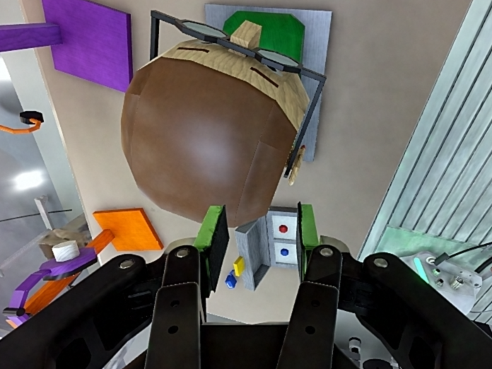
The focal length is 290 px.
How much does the wrist need to advance for the fingertips to be even with the spectacles @ <289, 66> in m? Leave out the unit.

0.094

In 3D, how far are the fingertips from the neckband @ <38, 116> in m? Leave out the unit.

0.371

which way to nudge the arm for the purple stand @ <102, 51>, left or right

left

Determine the axial distance between the fingertips and the purple stand @ <102, 51>. I need it in m. Leave out the unit.

0.337

in the cam frame, jaws up or down toward the spectacles @ <289, 66>

up

Is the point at <415, 103> at a distance of less than 0.8 m from the tips of the gripper fingers?

yes

Where is the spectacles @ <289, 66> left-right relative to the gripper fingers, and how far in m? Leave out the unit. Count right as positive.

0.016

